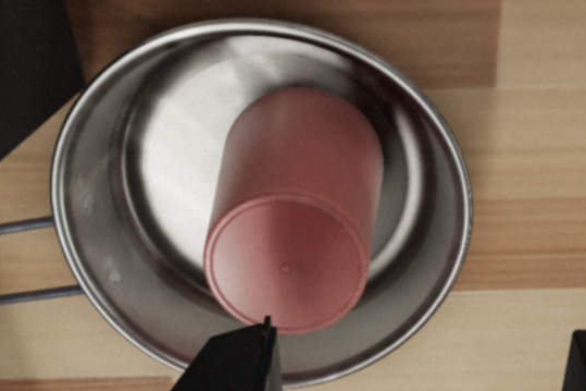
Q1. Please report the left/right offset of the red cup from the gripper. [millimeters]
A1. left by 26 mm

Q2. would 16 mm of forward travel leave the gripper short of the red cup
Write 1 for yes and 0 for no.
A2. 1

Q3. Would you say pixel (84,318) is left or right of the gripper?
A3. left

Q4. How far forward is pixel (266,44), measured from the fingertips along where the gripper points? [millimeters]
A4. approx. 74 mm

Q5. Does pixel (266,44) lie on the left-hand or right-hand side of the gripper?
A5. left

Q6. How far forward must the end effector still travel before its fingertips come level with pixel (84,318)? [millimeters]
A6. approx. 71 mm

Q7. how far to pixel (251,25) from the fingertips
[millimeters]
A7. approx. 75 mm

